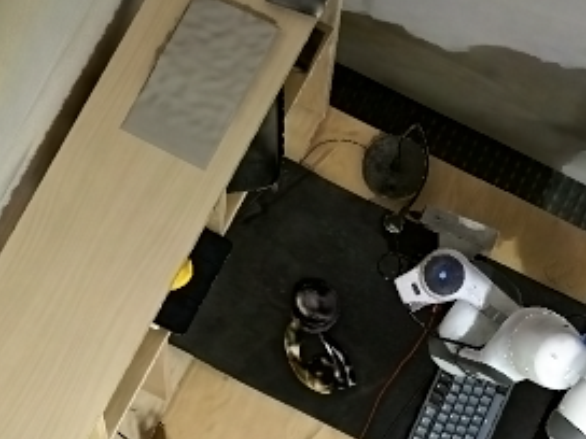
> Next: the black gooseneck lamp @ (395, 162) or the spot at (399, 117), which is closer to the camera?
That's the black gooseneck lamp @ (395, 162).
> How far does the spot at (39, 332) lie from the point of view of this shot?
It's 12.6 feet away.
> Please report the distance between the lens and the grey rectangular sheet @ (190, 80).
12.9 feet, roughly.
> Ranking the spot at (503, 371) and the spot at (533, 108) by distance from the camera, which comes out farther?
The spot at (533, 108) is farther.
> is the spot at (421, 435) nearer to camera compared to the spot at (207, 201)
no
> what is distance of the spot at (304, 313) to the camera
Looks like 15.1 feet.
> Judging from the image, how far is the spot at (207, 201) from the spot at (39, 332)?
1.0 feet
